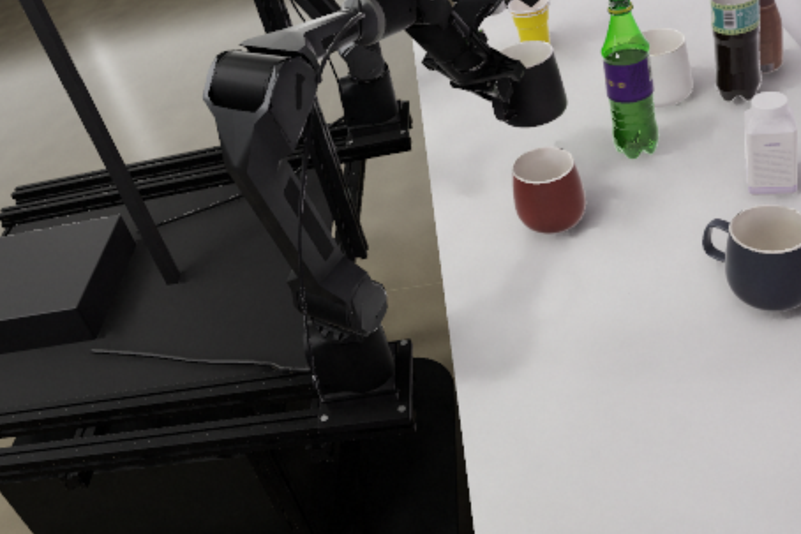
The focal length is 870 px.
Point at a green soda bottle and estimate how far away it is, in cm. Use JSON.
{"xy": [625, 39], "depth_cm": 112.2}
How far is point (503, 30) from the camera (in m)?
1.656
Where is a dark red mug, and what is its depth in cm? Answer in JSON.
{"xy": [563, 194], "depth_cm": 110.0}
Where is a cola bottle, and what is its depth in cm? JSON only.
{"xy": [741, 78], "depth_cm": 123.2}
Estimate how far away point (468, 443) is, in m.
0.912
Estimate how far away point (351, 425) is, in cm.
101.2
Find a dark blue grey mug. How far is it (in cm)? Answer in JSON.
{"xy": [775, 240], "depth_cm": 97.6}
